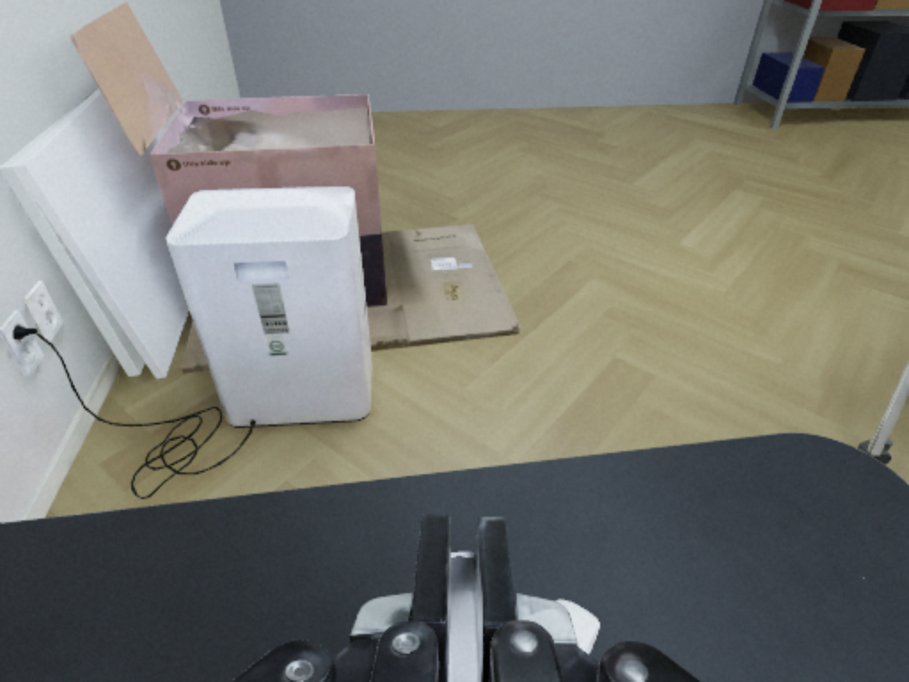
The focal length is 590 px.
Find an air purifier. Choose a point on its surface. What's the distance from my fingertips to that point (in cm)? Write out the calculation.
Where the fingertips would meet: at (460, 551), depth ≈ 15.3 cm
Air purifier: at (237, 247), depth ≈ 110.4 cm
Forward = object depth - fingertip depth = 110.4 - 15.3 = 95.1 cm
Right of the fingertips ≈ -41.0 cm
Down from the fingertips ≈ -23.0 cm
Total distance = √(forward² + right² + down²) = √(95.1² + (-41.0)² + (-23.0)²) = 106.1 cm
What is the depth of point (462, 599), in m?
0.158
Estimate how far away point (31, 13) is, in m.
1.300
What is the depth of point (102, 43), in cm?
136.9
